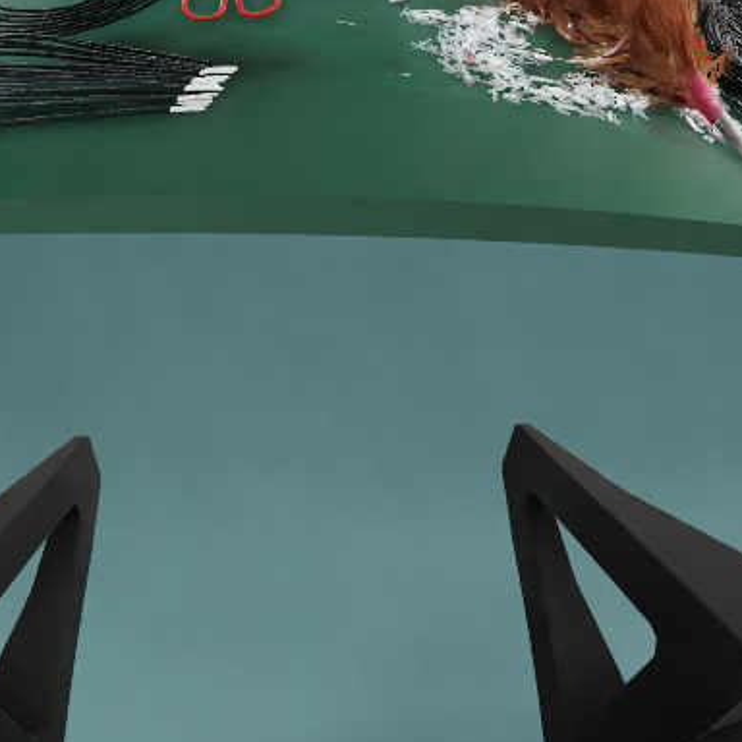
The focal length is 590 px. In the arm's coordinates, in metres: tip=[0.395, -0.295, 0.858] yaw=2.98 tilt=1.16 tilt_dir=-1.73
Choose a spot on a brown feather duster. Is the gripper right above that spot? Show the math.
Brown feather duster: at (648, 10)
Going straight down, the gripper lands at: (296, 634)
Offset right in the image ≈ 0.245 m
Offset up in the image ≈ 0.310 m
Image right, in the arm's axes = (cos(yaw), sin(yaw)) = (cos(2.98), sin(2.98)) = (-0.987, 0.161)
Image up, in the arm's axes = (-sin(yaw), cos(yaw)) = (-0.161, -0.987)
Move = offset right × image right + offset up × image up = 0.245 × (-0.987, 0.161) + 0.310 × (-0.161, -0.987) = (-0.292, -0.267) m
Goal = tip + move = (0.395, -0.295) + (-0.292, -0.267) = (0.103, -0.562) m
Length of the move = √((-0.292)² + (-0.267)²) = 0.396 m
Lined up (within 0.02 m)? 0.396 ≥ 0.02, so no
